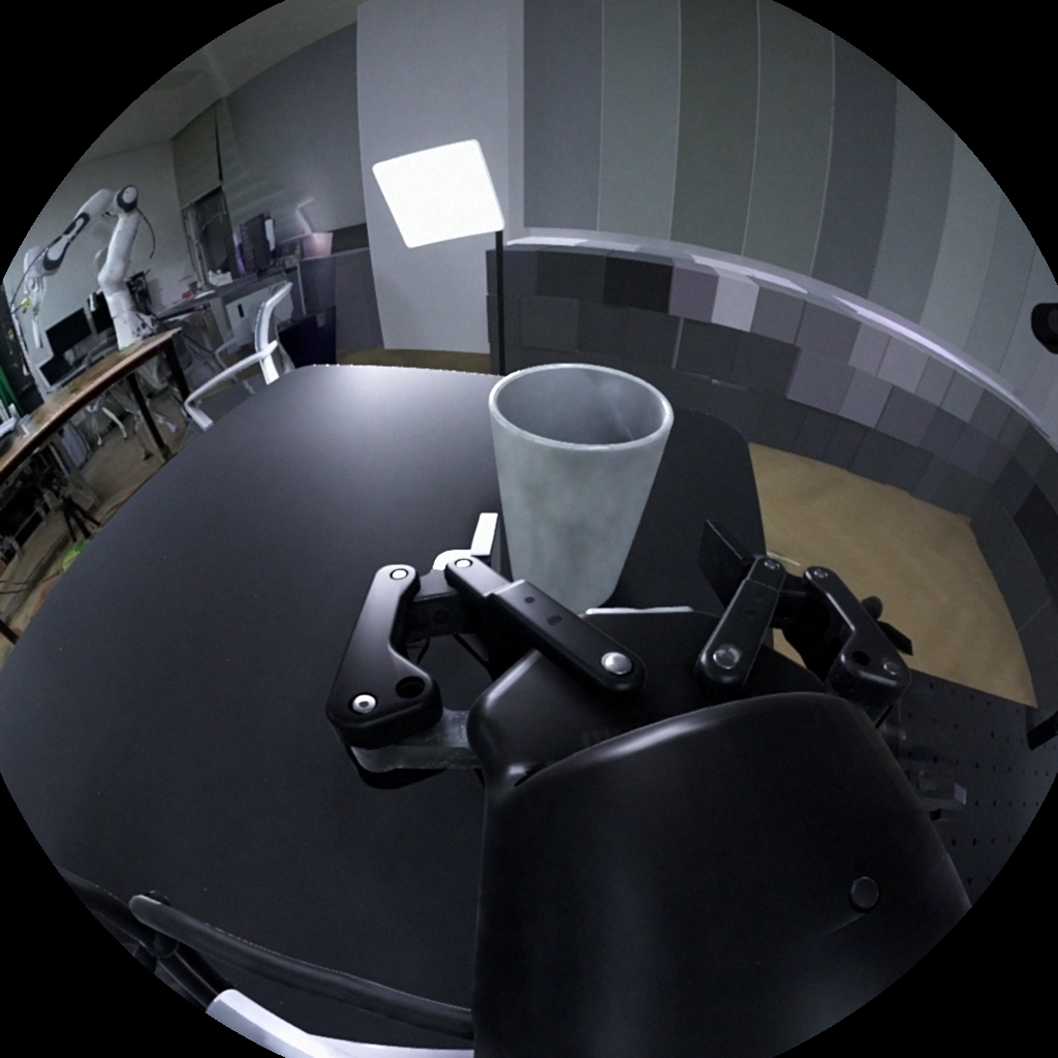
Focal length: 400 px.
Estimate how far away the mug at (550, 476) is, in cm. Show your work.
Actual span: about 7.3 cm
Edges: (496, 458), (644, 508)
Span in pixels = sqrt((644 - 496)^2 + (508 - 458)^2) = 156 px
Depth = focal length * actual span / span in pixels = 400 * 7.3 / 156 = 18.7 cm
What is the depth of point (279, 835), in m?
0.136
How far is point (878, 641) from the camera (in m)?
0.076
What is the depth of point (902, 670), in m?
0.065
